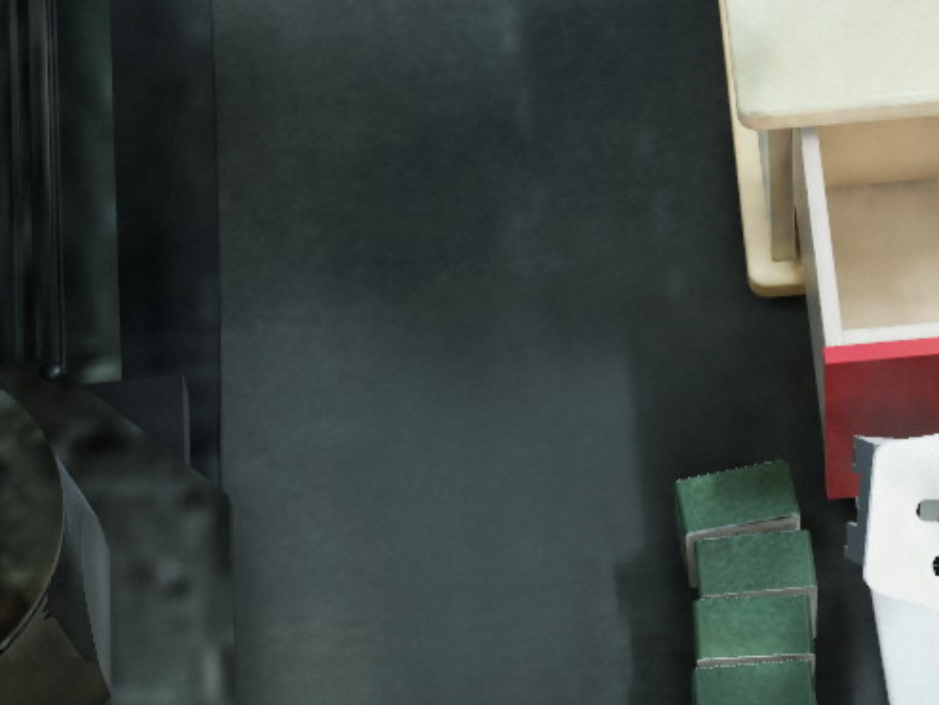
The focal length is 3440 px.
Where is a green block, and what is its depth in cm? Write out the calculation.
Position in the image: (725, 639)
Opposite edges: (694, 635), (813, 635)
Span in the image = 813 - 694 = 119 px
True span: about 3.7 cm
Depth = focal length * true span / span in the image = 3440 * 3.7 / 119 = 107.0 cm
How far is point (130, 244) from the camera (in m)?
1.211
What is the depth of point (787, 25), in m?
1.110
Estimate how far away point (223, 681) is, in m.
1.081
